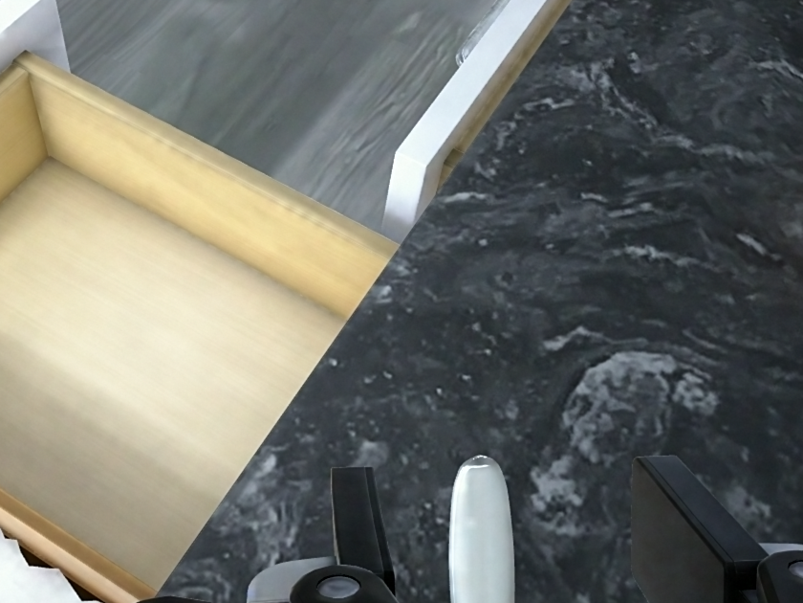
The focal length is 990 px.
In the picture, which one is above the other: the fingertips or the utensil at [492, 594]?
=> The fingertips appear above the utensil at [492, 594] in the picture.
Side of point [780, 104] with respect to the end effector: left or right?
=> Right, I think.
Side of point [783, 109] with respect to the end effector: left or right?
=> Right, I think.
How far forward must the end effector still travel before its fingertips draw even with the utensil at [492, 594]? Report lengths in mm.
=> 44 mm or so.
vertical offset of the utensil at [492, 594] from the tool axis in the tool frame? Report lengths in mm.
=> Go 39 mm down.
